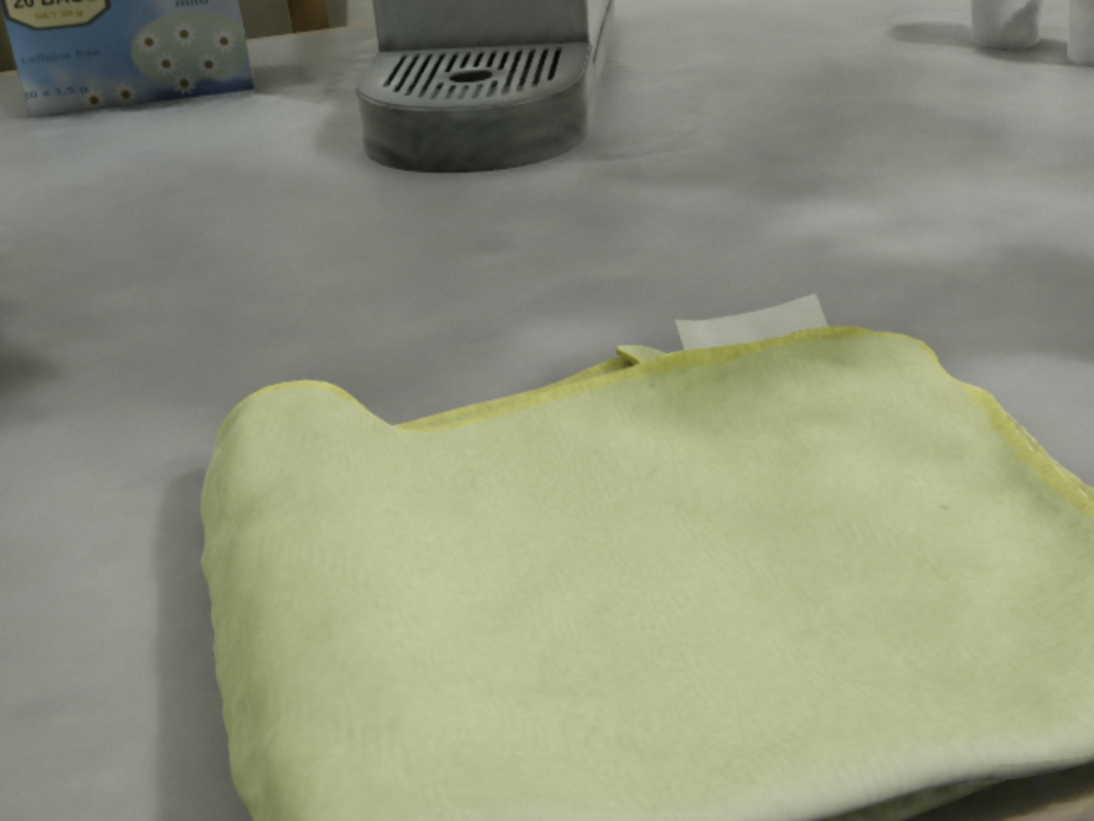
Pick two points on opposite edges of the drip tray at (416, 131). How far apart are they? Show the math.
Real size ≈ 10.8 cm
Opposite edges: (361, 136), (594, 100)
Apparent size = sqrt((594 - 361)^2 + (136 - 100)^2) = 236 px
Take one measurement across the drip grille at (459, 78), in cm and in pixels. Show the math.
Real size ≈ 10.4 cm
Opposite edges: (358, 83), (582, 72)
Apparent size = sqrt((582 - 358)^2 + (83 - 72)^2) = 224 px
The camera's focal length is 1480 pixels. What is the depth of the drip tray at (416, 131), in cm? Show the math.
Depth = focal length * real size / apparent size = 1480 * 10.8 / 236 = 67.7 cm
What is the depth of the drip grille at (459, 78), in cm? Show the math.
Depth = focal length * real size / apparent size = 1480 * 10.4 / 224 = 68.7 cm
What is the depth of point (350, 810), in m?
0.247
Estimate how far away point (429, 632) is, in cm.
30.5
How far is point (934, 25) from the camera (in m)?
0.849
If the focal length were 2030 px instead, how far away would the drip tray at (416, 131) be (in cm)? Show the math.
Depth = focal length * real size / apparent size = 2030 * 10.8 / 236 = 92.9 cm
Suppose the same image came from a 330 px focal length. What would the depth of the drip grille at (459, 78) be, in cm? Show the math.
Depth = focal length * real size / apparent size = 330 * 10.4 / 224 = 15.3 cm
